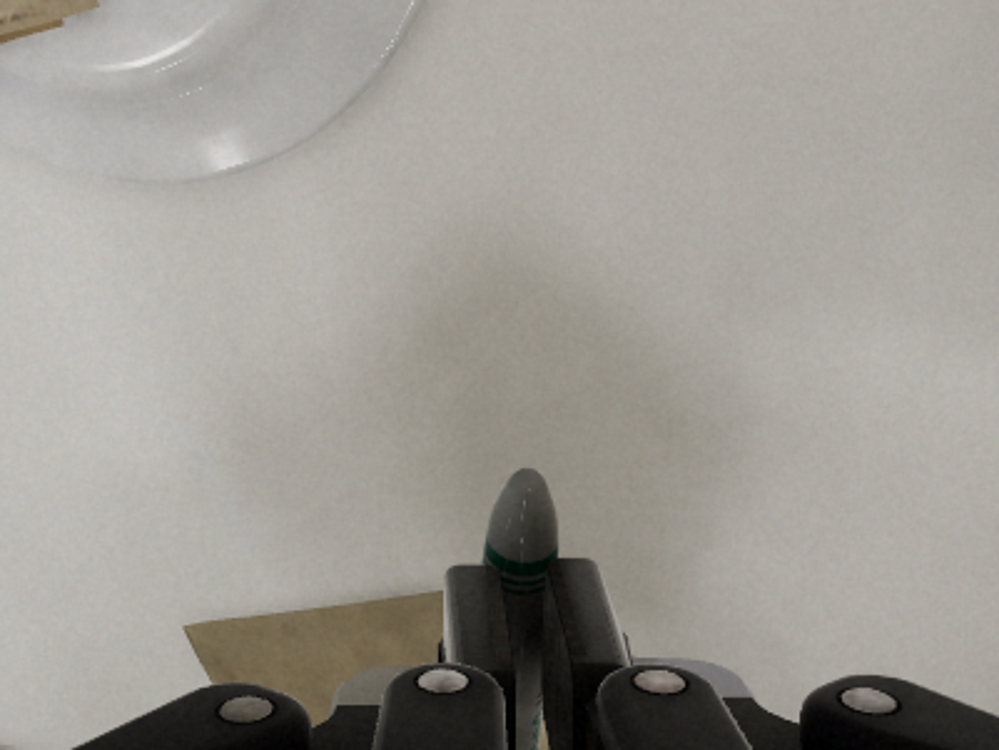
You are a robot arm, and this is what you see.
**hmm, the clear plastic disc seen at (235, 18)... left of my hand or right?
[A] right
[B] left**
[B]

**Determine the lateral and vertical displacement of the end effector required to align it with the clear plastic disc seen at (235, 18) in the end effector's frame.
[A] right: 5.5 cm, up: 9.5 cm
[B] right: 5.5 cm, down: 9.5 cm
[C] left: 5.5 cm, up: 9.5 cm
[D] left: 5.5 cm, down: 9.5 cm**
[C]

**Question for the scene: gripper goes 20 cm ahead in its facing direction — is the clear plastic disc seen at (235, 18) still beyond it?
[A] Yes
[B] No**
[B]

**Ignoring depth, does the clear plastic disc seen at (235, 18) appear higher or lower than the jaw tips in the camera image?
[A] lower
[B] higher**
[B]

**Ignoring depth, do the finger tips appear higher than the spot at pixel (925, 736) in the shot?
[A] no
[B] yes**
[B]

